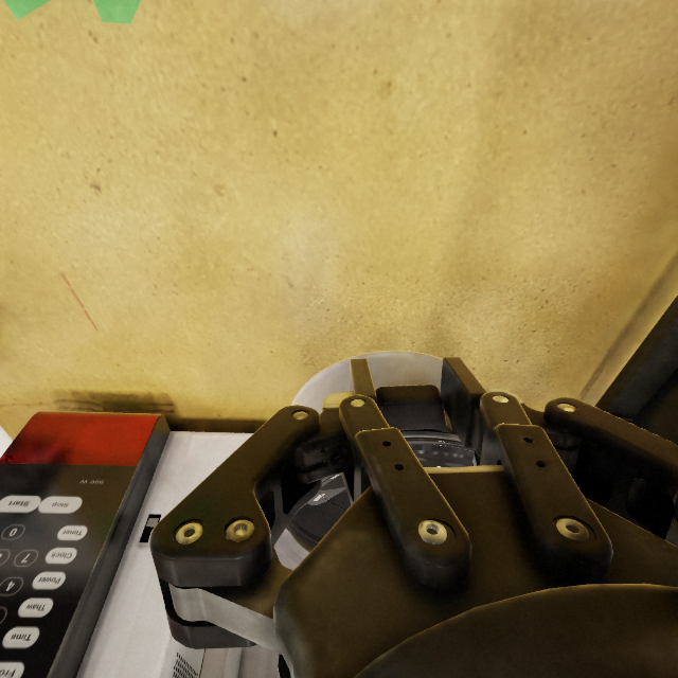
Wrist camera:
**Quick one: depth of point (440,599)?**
66 millimeters.

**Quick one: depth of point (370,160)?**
216 millimeters.

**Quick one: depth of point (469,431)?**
138 millimeters.

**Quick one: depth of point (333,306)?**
282 millimeters.

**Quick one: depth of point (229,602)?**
73 millimeters.

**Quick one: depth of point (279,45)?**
183 millimeters.

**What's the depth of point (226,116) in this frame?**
202 millimeters.

